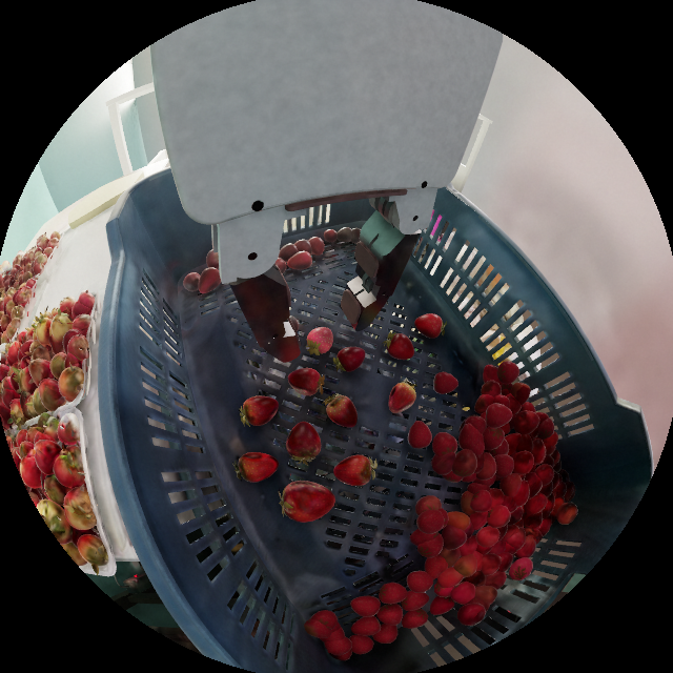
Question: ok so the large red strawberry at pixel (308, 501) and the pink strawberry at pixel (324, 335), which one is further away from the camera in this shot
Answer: pink strawberry

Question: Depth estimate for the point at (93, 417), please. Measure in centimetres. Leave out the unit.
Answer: 13.2

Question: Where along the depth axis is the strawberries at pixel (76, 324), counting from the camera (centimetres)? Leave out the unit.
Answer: 13.8

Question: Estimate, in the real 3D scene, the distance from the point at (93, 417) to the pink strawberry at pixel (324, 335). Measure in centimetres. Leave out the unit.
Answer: 26.4

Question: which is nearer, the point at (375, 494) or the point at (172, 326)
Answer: point at (375, 494)

